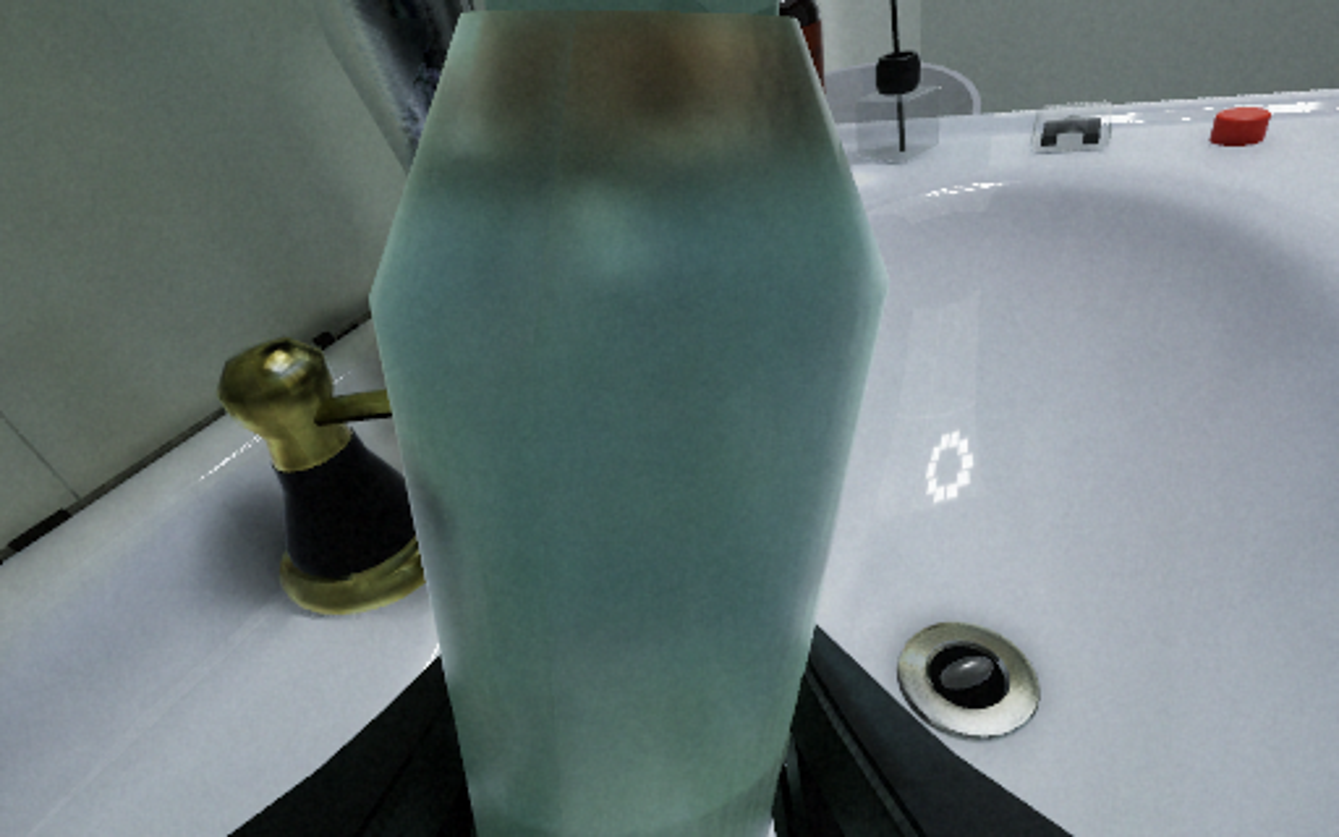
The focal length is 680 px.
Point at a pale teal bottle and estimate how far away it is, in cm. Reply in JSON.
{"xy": [647, 427], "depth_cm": 4.3}
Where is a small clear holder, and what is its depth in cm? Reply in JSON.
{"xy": [893, 129], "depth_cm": 51.4}
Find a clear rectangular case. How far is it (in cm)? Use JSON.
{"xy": [1057, 137], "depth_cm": 47.6}
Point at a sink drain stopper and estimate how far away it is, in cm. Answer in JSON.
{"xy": [958, 689], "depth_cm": 32.8}
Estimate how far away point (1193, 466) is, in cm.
35.0
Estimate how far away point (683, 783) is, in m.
0.06
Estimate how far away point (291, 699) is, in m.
0.22
